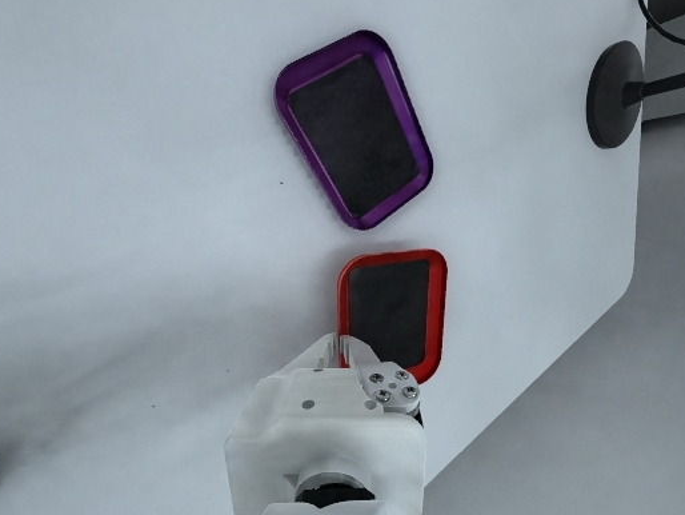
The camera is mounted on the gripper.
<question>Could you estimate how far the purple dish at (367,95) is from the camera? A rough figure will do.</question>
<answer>Estimated at 19 centimetres.</answer>
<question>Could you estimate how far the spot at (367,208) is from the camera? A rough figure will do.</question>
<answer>Estimated at 21 centimetres.</answer>
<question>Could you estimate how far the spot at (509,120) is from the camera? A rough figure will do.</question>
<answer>Estimated at 25 centimetres.</answer>
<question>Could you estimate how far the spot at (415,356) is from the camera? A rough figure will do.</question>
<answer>Estimated at 22 centimetres.</answer>
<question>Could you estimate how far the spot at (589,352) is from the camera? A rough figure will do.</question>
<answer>Estimated at 41 centimetres.</answer>
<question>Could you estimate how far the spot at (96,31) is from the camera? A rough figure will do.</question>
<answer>Estimated at 14 centimetres.</answer>
